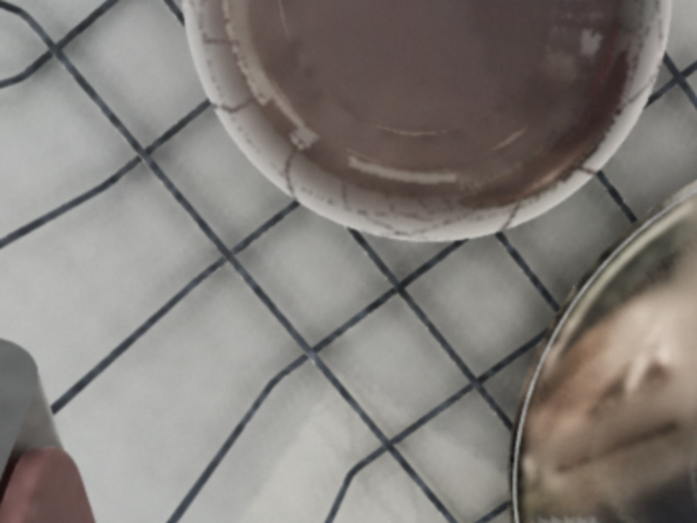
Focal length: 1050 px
the surface at (542,185) camera range = 7.4 inches
the surface at (12,219) depth (from camera) = 10.6 inches
the surface at (601,205) depth estimate = 9.9 inches
the surface at (456,174) observed depth = 7.0 inches
estimated 3D distance, the surface at (431,433) to the surface at (601,205) = 2.9 inches
depth at the surface at (129,138) = 10.0 inches
